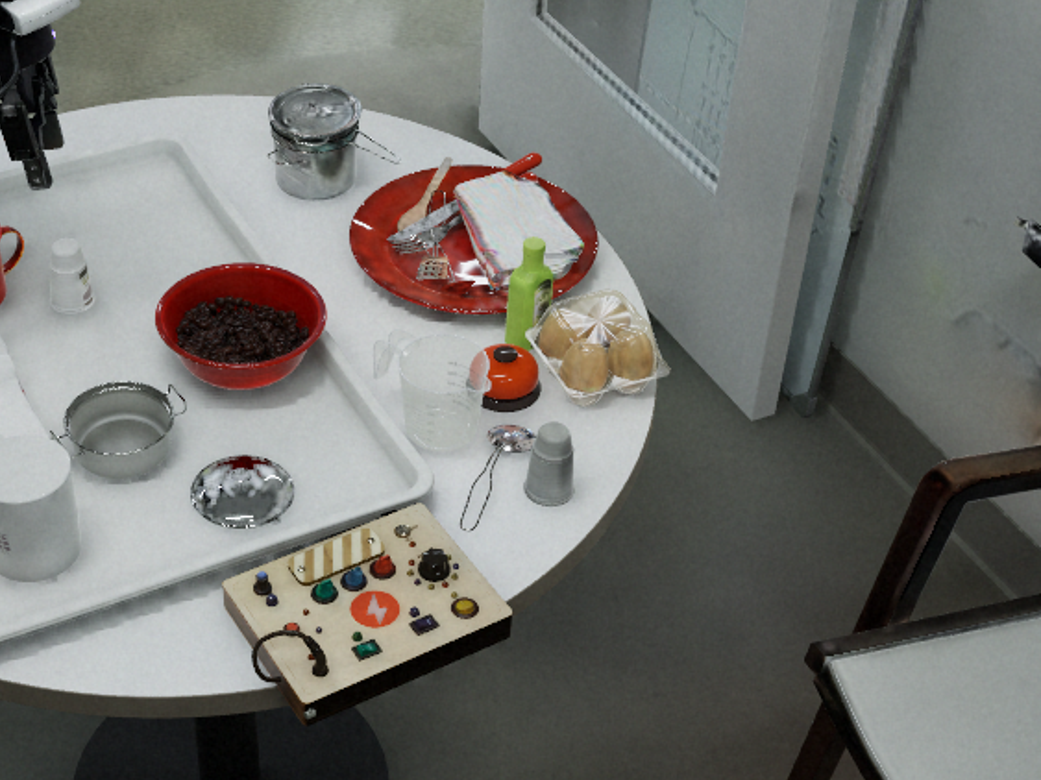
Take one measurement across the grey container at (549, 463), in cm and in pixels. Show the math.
True span: about 7.9 cm
Edge pixels: (549, 421), (549, 506)
Apparent span = 506 - 421 = 85 px
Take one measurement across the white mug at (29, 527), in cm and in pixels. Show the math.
True span: about 12.4 cm
Edge pixels: (16, 436), (37, 581)
Apparent span = sqrt((37 - 16)^2 + (581 - 436)^2) = 147 px
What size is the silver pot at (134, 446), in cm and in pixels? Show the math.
True span: about 10.1 cm
Edge pixels: (81, 393), (166, 454)
Apparent span = sqrt((166 - 81)^2 + (454 - 393)^2) = 105 px
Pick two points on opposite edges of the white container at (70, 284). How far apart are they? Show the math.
True span: about 8.0 cm
Edge pixels: (69, 238), (72, 316)
Apparent span = sqrt((72 - 69)^2 + (316 - 238)^2) = 78 px
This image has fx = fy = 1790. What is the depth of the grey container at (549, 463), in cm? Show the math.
Distance from the camera = focal length * true span / apparent span = 1790 * 7.9 / 85 = 166.4 cm
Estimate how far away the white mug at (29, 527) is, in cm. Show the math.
Distance from the camera = focal length * true span / apparent span = 1790 * 12.4 / 147 = 151.0 cm
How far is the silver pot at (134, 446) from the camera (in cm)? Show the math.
Distance from the camera = focal length * true span / apparent span = 1790 * 10.1 / 105 = 172.2 cm
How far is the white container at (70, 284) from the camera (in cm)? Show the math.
Distance from the camera = focal length * true span / apparent span = 1790 * 8.0 / 78 = 183.6 cm
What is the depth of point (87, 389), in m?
1.703
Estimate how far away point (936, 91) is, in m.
2.352
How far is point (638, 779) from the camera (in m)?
2.256
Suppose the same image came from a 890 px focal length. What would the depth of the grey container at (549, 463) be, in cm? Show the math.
Distance from the camera = focal length * true span / apparent span = 890 * 7.9 / 85 = 82.7 cm
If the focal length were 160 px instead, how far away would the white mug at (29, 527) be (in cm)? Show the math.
Distance from the camera = focal length * true span / apparent span = 160 * 12.4 / 147 = 13.5 cm
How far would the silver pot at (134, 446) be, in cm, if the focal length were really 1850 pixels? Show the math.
Distance from the camera = focal length * true span / apparent span = 1850 * 10.1 / 105 = 178.0 cm
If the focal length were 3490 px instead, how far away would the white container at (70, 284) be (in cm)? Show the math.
Distance from the camera = focal length * true span / apparent span = 3490 * 8.0 / 78 = 357.9 cm
